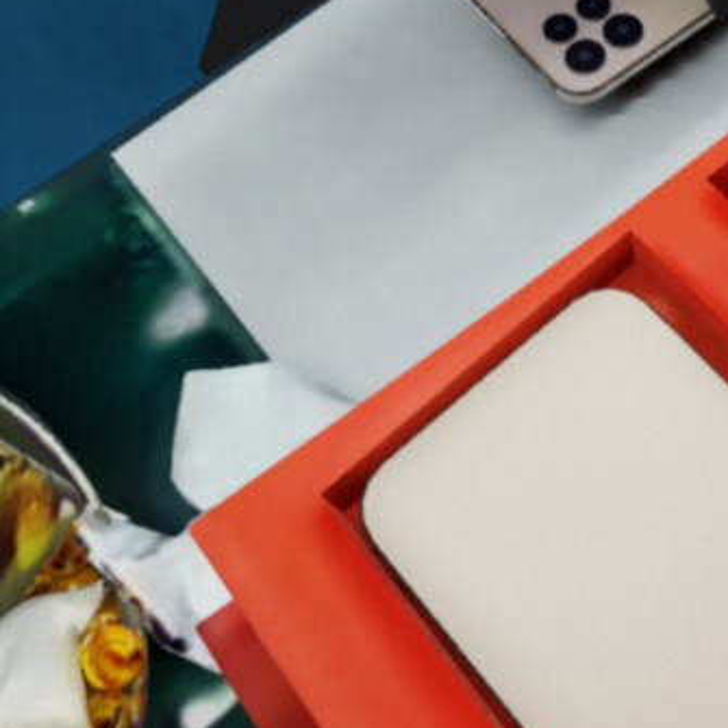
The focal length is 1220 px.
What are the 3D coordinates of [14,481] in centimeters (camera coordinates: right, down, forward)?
(-10.1, 3.3, 38.0)

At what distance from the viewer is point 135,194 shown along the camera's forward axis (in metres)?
0.488

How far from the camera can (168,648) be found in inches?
15.53

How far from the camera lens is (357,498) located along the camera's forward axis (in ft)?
0.887

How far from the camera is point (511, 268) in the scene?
1.397 ft

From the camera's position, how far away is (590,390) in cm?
26.0

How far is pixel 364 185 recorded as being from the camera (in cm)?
45.5

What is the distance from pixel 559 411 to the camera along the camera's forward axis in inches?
10.24

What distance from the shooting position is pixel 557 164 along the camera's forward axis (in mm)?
438

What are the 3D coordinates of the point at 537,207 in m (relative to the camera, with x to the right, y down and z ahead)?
(0.062, -0.056, 0.433)

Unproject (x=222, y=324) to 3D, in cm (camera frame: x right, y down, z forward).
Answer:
(-5.0, -1.5, 45.4)

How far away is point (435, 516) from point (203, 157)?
258 millimetres

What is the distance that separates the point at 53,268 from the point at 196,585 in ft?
0.490

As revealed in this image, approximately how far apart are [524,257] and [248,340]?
10.4cm

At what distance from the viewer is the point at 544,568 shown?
251mm

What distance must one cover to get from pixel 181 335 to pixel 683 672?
0.262 m

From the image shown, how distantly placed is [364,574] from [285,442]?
17.1cm
